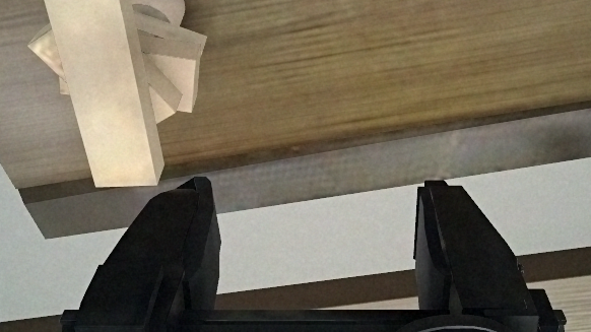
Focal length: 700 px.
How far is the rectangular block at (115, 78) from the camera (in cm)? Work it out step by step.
Real size ≈ 3.1 cm
Edges: (68, 88), (146, 72)
Size in the image = sqrt((146 - 68)^2 + (88 - 72)^2) = 80 px
Distance = focal length * real size / size in the image = 700 * 3.1 / 80 = 27.1 cm
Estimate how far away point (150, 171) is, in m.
0.308
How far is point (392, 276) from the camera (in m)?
0.297
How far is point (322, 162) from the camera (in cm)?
41.7
